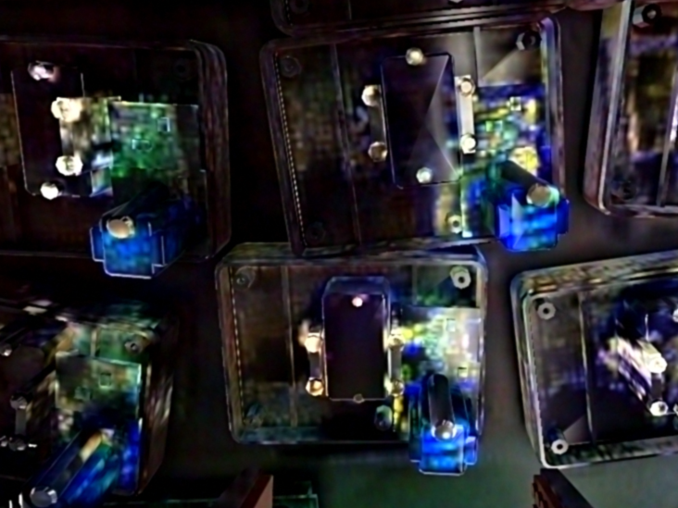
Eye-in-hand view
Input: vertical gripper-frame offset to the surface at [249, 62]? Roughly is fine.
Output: Should be 0.13 m up.
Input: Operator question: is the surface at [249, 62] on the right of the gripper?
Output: no
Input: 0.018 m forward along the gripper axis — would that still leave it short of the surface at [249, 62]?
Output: yes
